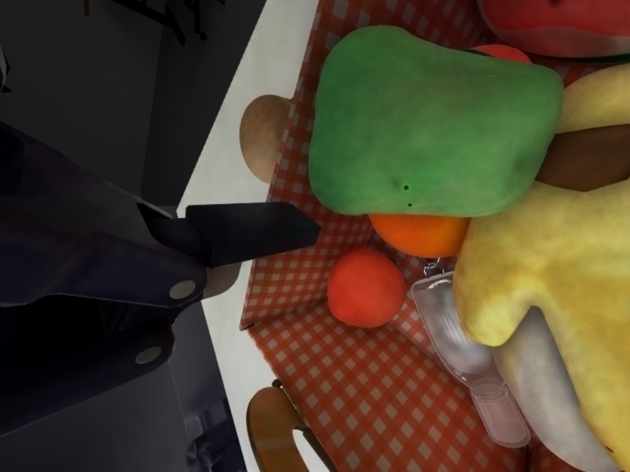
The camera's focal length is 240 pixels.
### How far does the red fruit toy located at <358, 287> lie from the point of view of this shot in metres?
Somewhere near 0.138 m.

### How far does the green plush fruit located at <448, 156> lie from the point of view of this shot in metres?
Somewhere near 0.066 m.

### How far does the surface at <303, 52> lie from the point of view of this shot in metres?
Somewhere near 0.230 m.

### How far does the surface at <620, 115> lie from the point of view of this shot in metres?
Somewhere near 0.067 m.

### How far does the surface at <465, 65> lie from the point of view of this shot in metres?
Somewhere near 0.065 m.

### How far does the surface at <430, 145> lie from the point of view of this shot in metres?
Somewhere near 0.067 m.

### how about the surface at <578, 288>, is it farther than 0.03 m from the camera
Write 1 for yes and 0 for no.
1

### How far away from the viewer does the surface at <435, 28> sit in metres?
0.108 m.

